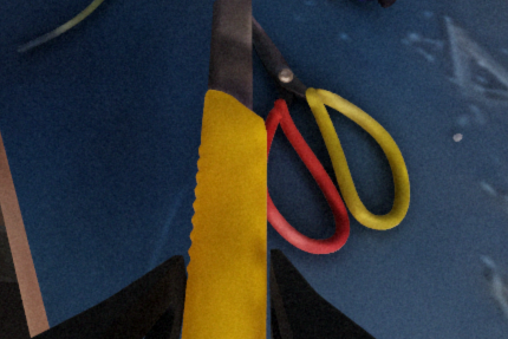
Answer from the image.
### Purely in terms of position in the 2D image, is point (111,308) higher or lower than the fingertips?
lower

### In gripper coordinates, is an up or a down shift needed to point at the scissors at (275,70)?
up

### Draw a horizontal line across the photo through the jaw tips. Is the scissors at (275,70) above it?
yep

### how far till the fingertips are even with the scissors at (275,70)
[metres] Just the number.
0.120

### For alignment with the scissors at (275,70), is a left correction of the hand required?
nope

